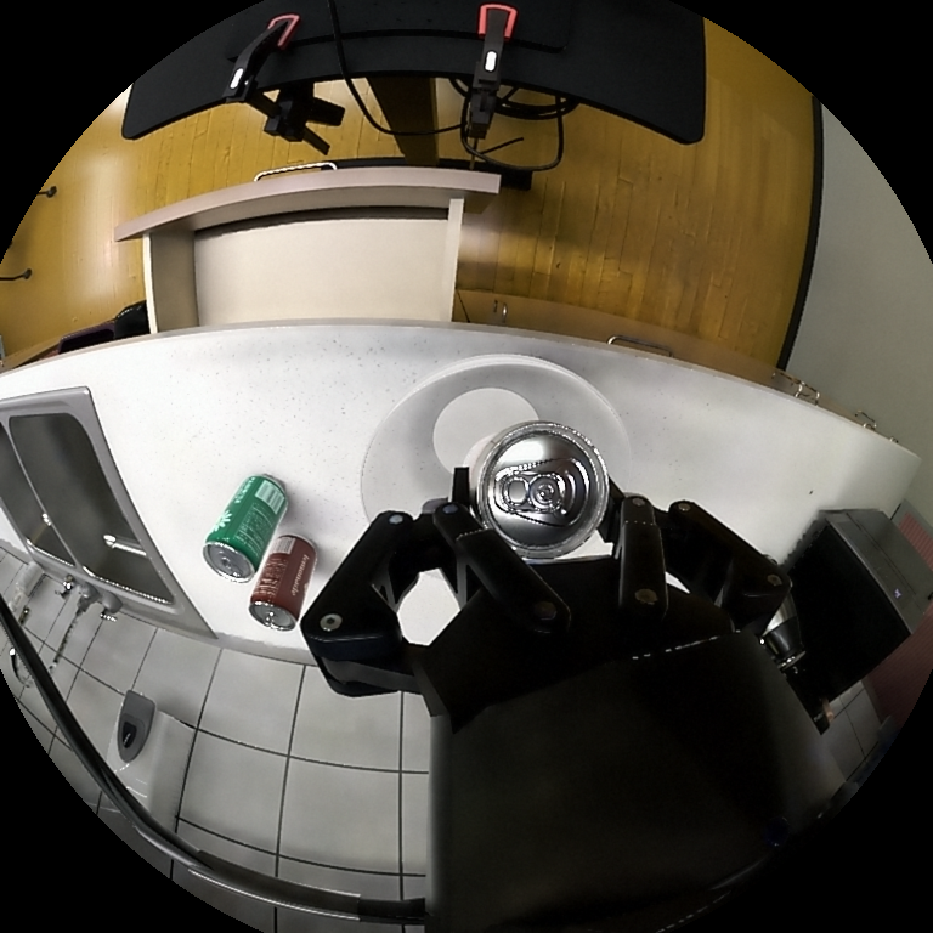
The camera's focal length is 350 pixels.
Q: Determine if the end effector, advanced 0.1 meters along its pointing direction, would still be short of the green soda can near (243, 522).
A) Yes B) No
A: B)
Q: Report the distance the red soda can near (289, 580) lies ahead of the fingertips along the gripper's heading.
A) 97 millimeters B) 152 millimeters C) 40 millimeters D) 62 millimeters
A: A)
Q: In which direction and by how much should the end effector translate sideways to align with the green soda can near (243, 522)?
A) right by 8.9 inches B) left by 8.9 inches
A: B)
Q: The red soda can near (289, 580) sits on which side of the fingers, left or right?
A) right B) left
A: B)
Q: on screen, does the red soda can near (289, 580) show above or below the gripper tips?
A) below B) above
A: A)
